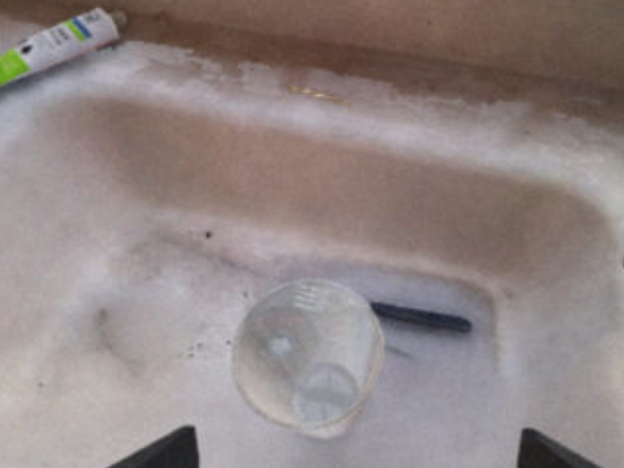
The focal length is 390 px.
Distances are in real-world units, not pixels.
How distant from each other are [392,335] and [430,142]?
15.8cm

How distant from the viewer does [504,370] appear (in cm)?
27.9

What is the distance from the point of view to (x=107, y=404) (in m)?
0.305

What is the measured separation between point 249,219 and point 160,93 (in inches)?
4.90

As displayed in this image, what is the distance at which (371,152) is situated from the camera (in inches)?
12.00

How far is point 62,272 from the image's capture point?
0.361 meters

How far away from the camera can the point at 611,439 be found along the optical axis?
183mm

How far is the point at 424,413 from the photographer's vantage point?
273mm

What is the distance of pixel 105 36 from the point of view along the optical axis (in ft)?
1.214

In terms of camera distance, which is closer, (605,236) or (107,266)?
(605,236)

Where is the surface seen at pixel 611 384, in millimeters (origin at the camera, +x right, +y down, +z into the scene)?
(173, 87, 195)

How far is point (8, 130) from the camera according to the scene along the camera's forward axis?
333 millimetres

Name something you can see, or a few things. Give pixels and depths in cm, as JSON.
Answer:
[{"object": "fork", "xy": [416, 317], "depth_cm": 30.5}, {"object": "clear drinking glass", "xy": [302, 331], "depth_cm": 23.4}]

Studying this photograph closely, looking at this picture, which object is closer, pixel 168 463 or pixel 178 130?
pixel 168 463

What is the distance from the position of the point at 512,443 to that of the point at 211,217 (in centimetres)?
32.0

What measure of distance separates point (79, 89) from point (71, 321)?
0.190 metres

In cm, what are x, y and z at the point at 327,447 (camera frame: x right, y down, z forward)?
(1.3, 15.5, 27.0)

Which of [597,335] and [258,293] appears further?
[258,293]
